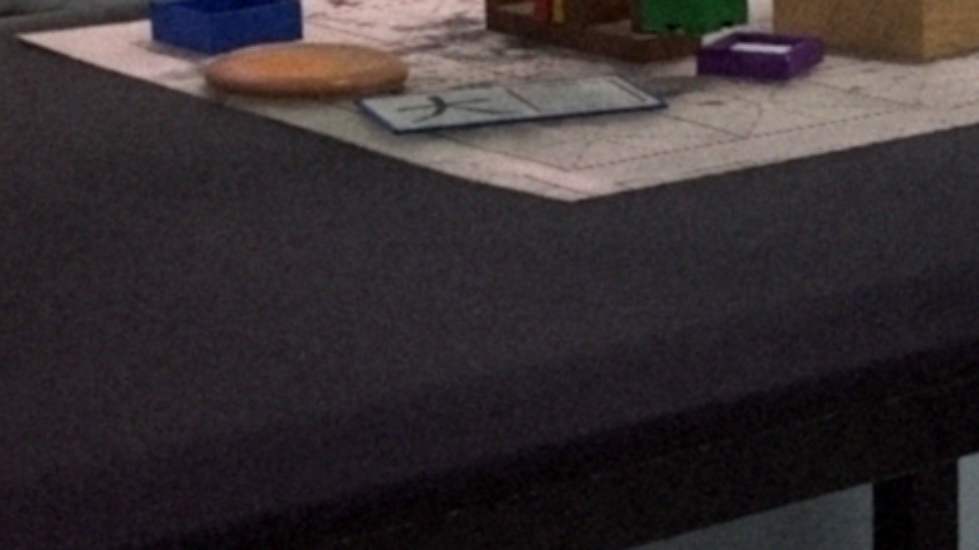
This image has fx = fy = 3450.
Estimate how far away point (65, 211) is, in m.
1.484
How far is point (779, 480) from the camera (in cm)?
131.7
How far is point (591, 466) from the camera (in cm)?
119.9
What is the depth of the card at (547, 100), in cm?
170.6
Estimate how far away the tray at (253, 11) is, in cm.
183.7
